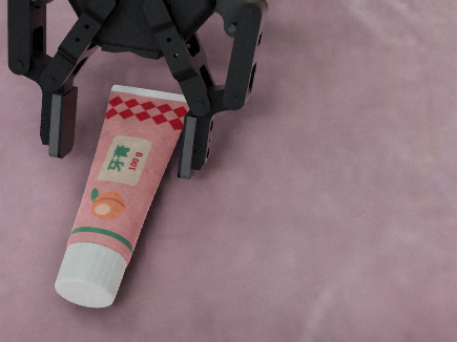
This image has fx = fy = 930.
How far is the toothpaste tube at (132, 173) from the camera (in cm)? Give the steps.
Real span ≈ 4.0 cm
Edges: (93, 160), (159, 182)
Apparent span = √((159 - 93)² + (182 - 160)²) = 70 px
Depth = focal length · real span / apparent span = 930 · 4.0 / 70 = 53.1 cm
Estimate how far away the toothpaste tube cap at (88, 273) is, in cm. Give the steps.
Real span ≈ 3.2 cm
Edges: (61, 265), (119, 284)
Apparent span = √((119 - 61)² + (284 - 265)²) = 61 px
Depth = focal length · real span / apparent span = 930 · 3.2 / 61 = 48.8 cm
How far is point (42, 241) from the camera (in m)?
0.517
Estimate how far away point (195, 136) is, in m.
0.509
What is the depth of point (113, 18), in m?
0.492
